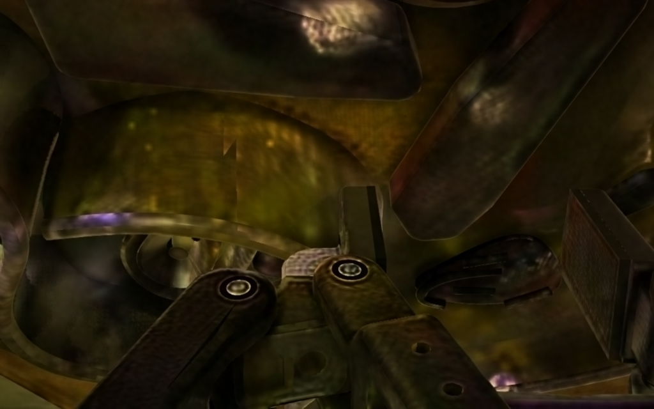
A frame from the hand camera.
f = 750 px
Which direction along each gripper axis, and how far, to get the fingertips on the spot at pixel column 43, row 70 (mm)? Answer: 96 mm left, 34 mm up and 9 mm forward
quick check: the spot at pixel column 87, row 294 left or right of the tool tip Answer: Left
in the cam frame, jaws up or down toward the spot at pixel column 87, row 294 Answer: Down
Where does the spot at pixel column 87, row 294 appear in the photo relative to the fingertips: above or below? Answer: Below
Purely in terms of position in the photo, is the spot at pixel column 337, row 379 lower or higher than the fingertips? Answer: Lower
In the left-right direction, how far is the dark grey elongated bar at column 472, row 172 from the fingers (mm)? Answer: 7 mm right
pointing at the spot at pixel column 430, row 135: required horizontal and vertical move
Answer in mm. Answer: 5 mm left and 12 mm up
